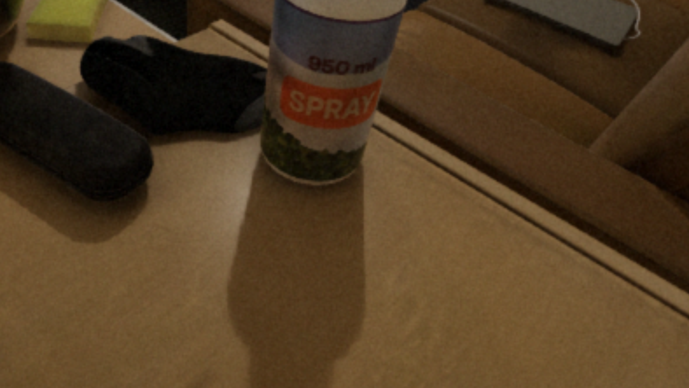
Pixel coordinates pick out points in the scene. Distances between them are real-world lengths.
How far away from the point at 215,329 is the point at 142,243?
0.273ft

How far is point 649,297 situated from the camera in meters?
0.427

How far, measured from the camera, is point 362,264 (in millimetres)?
394

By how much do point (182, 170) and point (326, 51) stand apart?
151mm

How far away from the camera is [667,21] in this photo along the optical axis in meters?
1.469

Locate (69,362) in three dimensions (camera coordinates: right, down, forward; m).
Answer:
(-0.158, 0.097, 0.298)

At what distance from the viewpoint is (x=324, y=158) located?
415mm

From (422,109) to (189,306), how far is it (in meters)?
0.359

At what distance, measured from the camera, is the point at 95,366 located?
0.300 metres

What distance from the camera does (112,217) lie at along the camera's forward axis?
0.376 metres

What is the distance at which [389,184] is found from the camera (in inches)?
17.99

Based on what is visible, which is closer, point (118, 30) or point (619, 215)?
point (619, 215)

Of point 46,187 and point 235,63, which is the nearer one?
point 46,187

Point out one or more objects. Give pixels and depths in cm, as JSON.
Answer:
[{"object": "black glasses case", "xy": [49, 116], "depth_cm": 37.9}, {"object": "white spray bottle", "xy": [341, 70], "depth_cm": 36.3}, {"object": "yellow sponge", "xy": [65, 9], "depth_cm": 57.9}]

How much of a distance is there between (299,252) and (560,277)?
18.4 centimetres

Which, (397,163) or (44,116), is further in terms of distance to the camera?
(397,163)

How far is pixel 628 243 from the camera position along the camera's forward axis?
531 millimetres

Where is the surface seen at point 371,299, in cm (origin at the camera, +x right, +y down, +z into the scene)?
(1.5, 7.0, 37.5)
